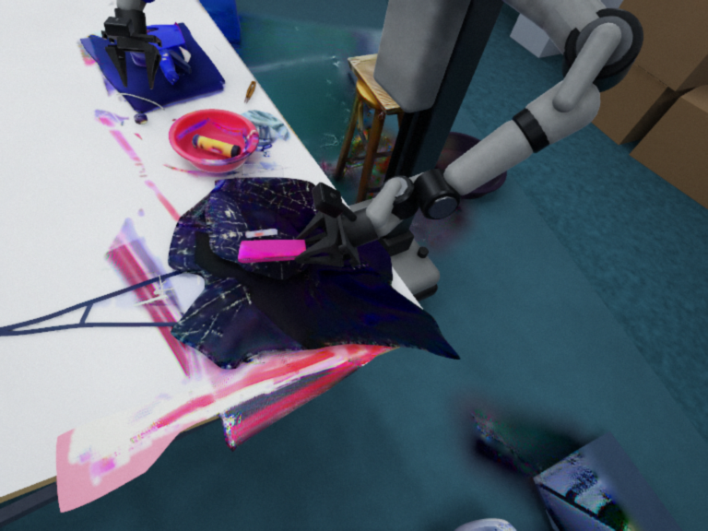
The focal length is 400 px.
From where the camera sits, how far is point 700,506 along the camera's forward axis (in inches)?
54.92

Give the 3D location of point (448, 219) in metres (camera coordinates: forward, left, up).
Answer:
(2.011, -0.471, 0.227)

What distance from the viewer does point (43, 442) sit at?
0.536 meters

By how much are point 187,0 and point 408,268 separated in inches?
45.80

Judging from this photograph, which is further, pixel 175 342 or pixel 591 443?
pixel 591 443

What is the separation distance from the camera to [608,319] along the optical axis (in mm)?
1810

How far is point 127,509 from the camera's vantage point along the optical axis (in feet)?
3.707

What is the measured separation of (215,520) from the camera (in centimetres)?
114.8

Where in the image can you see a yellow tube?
[210, 143]

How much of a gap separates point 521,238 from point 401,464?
125.5 cm

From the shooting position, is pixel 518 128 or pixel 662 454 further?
pixel 662 454

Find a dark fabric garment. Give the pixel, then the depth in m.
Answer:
(265,313), 0.678 m

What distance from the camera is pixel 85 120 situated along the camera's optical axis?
0.900 metres

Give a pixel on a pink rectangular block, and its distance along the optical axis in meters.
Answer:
[288,253], 0.678 meters

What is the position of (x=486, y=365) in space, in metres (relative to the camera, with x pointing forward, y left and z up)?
(1.575, -0.516, -0.390)

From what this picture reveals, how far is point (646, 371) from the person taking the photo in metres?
1.680

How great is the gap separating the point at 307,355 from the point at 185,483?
831 millimetres

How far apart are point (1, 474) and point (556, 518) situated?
4.557 feet

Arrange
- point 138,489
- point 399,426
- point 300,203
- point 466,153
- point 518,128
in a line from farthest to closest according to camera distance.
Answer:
point 399,426
point 138,489
point 300,203
point 466,153
point 518,128

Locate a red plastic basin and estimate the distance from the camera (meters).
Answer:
(183, 126), 0.882 meters

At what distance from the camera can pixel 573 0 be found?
0.527 metres

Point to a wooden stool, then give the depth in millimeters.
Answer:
(362, 93), 1518 millimeters
